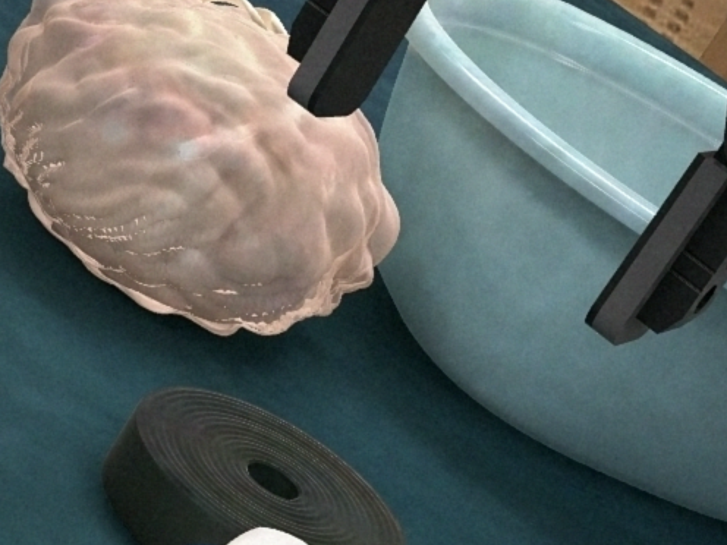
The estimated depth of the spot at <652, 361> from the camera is 784 mm.
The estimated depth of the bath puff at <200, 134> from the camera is 704 mm.
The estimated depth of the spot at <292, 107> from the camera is 722 mm.
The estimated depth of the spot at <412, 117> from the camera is 831 mm.
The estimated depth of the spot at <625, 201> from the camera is 753 mm.
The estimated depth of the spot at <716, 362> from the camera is 781 mm.
